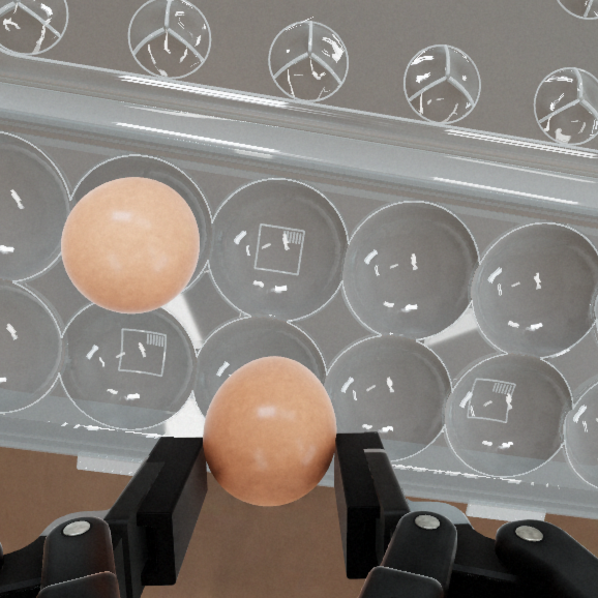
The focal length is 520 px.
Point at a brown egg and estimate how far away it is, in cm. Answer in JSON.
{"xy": [256, 409], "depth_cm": 14.4}
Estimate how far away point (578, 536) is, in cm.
23.4
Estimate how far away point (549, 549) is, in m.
0.10
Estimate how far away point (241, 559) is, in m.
0.23
